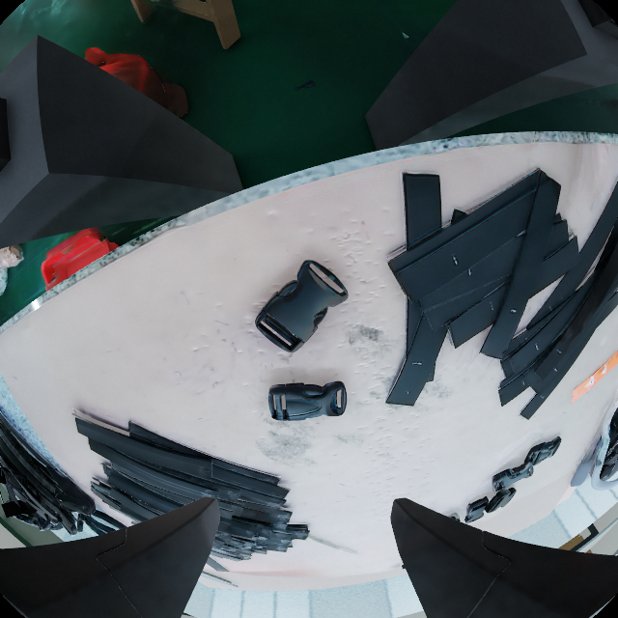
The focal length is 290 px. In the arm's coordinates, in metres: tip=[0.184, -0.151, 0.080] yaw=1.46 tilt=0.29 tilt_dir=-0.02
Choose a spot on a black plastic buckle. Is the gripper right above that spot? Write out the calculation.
Black plastic buckle: pixel (302, 308)
Where the gripper would land: (302, 368)
Gap right in the image ≈ 0.001 m
Gap up in the image ≈ 0.041 m
Image right, in the arm's axes = (cos(yaw), sin(yaw)) = (cos(1.46), sin(1.46)) = (0.111, 0.994)
Image up, in the arm's axes = (-sin(yaw), cos(yaw)) = (-0.994, 0.111)
Move = gap right × image right + gap up × image up = 0.001 × (0.111, 0.994) + 0.041 × (-0.994, 0.111) = (-0.041, 0.006) m
New position = tip + move = (0.184, -0.151) + (-0.041, 0.006) = (0.143, -0.145) m
Distance to move = √((-0.041)² + 0.006²) = 0.041 m
Lined up (within 0.02 m)? 0.041 ≥ 0.02, so no
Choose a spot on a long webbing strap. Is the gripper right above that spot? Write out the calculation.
Long webbing strap: pixel (515, 363)
Where the gripper would land: (302, 368)
Gap right in the image ≈ 0.148 m
Gap up in the image ≈ -0.004 m
Image right, in the arm's axes = (cos(yaw), sin(yaw)) = (cos(1.46), sin(1.46)) = (0.111, 0.994)
Image up, in the arm's axes = (-sin(yaw), cos(yaw)) = (-0.994, 0.111)
Move = gap right × image right + gap up × image up = 0.148 × (0.111, 0.994) + (-0.004) × (-0.994, 0.111) = (0.020, 0.147) m
New position = tip + move = (0.184, -0.151) + (0.020, 0.147) = (0.204, -0.004) m
Distance to move = √(0.020² + 0.147²) = 0.148 m
Lined up (within 0.02 m)? 0.148 ≥ 0.02, so no
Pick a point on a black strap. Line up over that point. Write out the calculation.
Black strap: pixel (147, 493)
Where the gripper would land: (302, 368)
Gap right in the image ≈ -0.143 m
Gap up in the image ≈ -0.134 m
Image right, in the arm's axes = (cos(yaw), sin(yaw)) = (cos(1.46), sin(1.46)) = (0.111, 0.994)
Image up, in the arm's axes = (-sin(yaw), cos(yaw)) = (-0.994, 0.111)
Move = gap right × image right + gap up × image up = -0.143 × (0.111, 0.994) + (-0.134) × (-0.994, 0.111) = (0.117, -0.157) m
New position = tip + move = (0.184, -0.151) + (0.117, -0.157) = (0.301, -0.308) m
Distance to move = √(0.117² + (-0.157)²) = 0.196 m
Already lined up (within 0.02 m)? 0.196 ≥ 0.02, so no
